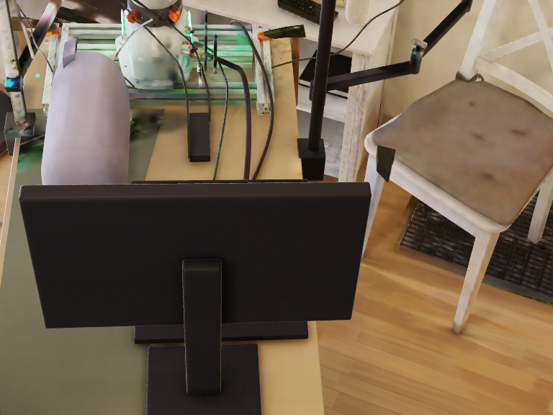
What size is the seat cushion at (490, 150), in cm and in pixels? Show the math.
True size ~ 40.8 cm
Edges: (417, 99), (539, 184)
Size in the image = sqrt((539 - 417)**2 + (184 - 99)**2) = 149 px
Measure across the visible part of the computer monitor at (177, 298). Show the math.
True size ~ 50.3 cm
Edges: (39, 300), (354, 297)
Size in the image = sqrt((354 - 39)**2 + (300 - 297)**2) = 315 px
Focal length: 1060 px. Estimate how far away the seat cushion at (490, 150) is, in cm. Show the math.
Depth = focal length * true size / size in the image = 1060 * 40.8 / 149 = 290.3 cm
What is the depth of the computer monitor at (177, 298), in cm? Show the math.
Depth = focal length * true size / size in the image = 1060 * 50.3 / 315 = 169.3 cm
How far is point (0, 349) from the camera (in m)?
1.91
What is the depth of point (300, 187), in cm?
156.1
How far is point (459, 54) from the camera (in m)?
3.16
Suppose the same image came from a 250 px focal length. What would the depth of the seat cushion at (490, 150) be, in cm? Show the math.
Depth = focal length * true size / size in the image = 250 * 40.8 / 149 = 68.5 cm
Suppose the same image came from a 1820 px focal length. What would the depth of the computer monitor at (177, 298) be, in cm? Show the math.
Depth = focal length * true size / size in the image = 1820 * 50.3 / 315 = 290.6 cm
